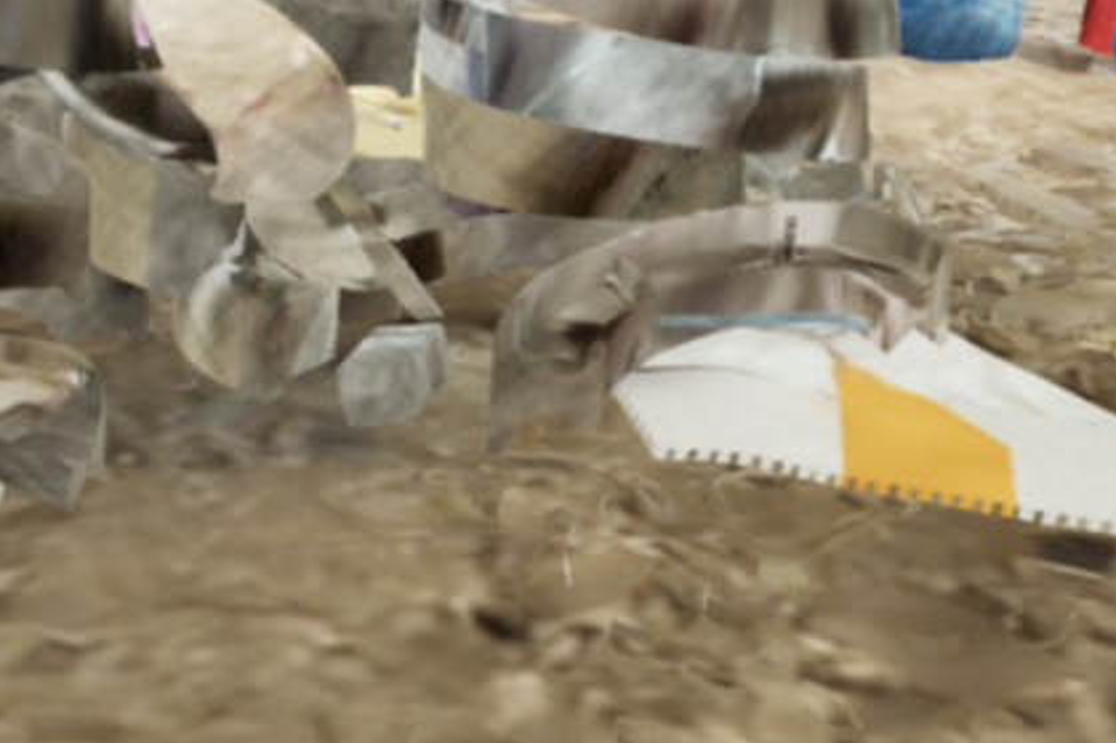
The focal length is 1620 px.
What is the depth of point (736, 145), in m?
0.43
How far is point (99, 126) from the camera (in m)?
0.39
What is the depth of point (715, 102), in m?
0.42
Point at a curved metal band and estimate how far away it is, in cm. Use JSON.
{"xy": [494, 59], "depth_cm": 43.6}
